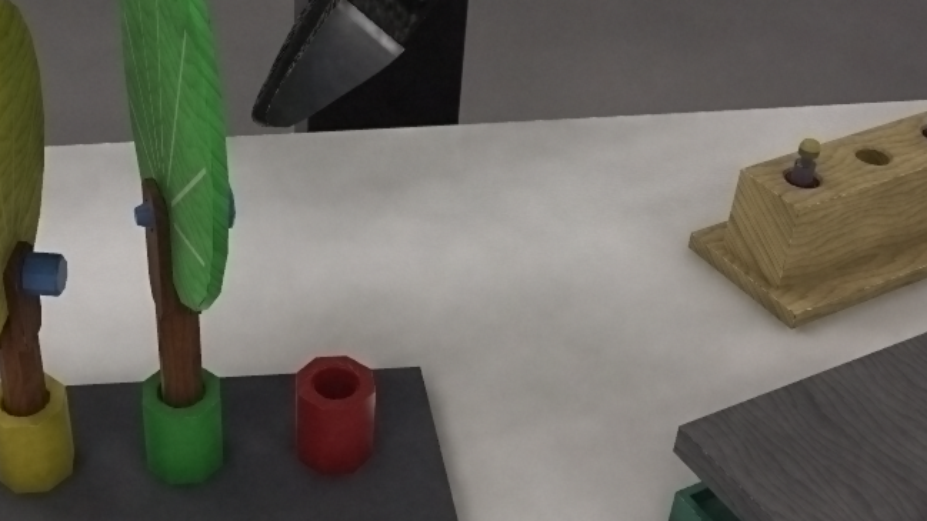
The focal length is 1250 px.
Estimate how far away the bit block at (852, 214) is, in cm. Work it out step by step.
Real size: about 8.3 cm
Opposite edges: (825, 142), (882, 295)
Size in pixels = sqrt((882 - 825)^2 + (295 - 142)^2) = 163 px
Depth = focal length * real size / size in pixels = 1250 * 8.3 / 163 = 63.7 cm
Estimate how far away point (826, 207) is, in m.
0.61
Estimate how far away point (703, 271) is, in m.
0.66
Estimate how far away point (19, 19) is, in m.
0.46
